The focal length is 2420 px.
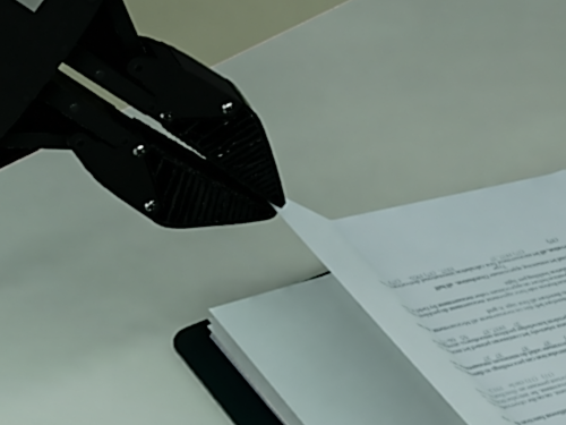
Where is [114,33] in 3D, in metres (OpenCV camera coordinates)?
(-0.064, -0.068, 0.916)

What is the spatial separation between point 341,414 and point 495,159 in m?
0.20

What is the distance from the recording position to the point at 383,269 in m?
1.00

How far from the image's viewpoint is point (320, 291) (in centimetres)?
103.4

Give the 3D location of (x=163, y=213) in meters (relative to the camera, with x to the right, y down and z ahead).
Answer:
(-0.047, 0.000, 0.952)

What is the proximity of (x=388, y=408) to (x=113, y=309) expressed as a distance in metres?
0.13

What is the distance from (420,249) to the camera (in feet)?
3.34

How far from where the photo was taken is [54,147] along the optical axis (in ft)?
3.03

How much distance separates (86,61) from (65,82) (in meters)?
0.02

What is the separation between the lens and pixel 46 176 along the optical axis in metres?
1.10

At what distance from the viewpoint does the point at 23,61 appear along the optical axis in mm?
885

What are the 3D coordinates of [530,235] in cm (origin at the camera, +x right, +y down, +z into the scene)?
(10.7, 1.0, 104.3)

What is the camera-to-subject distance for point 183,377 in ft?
3.30

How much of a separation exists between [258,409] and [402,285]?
7.8 cm

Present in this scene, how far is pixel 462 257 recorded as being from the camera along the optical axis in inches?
40.15

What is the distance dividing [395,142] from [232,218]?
0.18 m

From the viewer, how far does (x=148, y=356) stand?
3.334 ft

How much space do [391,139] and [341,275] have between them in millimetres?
194
